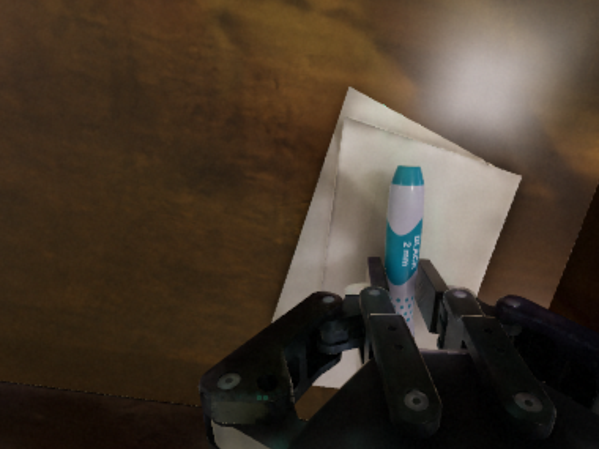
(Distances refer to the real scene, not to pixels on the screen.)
<question>Give an estimate of the distance between the point at (119, 144) and the point at (117, 396).</question>
<answer>17.8 centimetres</answer>
<question>Judging from the image, how far is the point at (393, 328) from the point at (364, 115)?</question>
<answer>12.1 centimetres</answer>
<question>43 centimetres: is the point at (119, 144) farther than that from the camera? True or false?</question>
<answer>false</answer>
<question>Where along the depth axis is the point at (117, 396), counting from the camera?</question>
<answer>24.9 centimetres</answer>
<question>What's nearer the camera in this picture, the point at (147, 287) or the point at (364, 115)?</question>
<answer>the point at (364, 115)</answer>
<question>Compared with the point at (185, 136), is the point at (393, 328) farther from the camera? True or false?</question>
<answer>false</answer>
<question>Find the depth of the point at (262, 37).</question>
<answer>17.6 centimetres</answer>
<question>How far apart, point to point, are the point at (185, 136) and the point at (147, 287)?</question>
<answer>9.9 centimetres</answer>
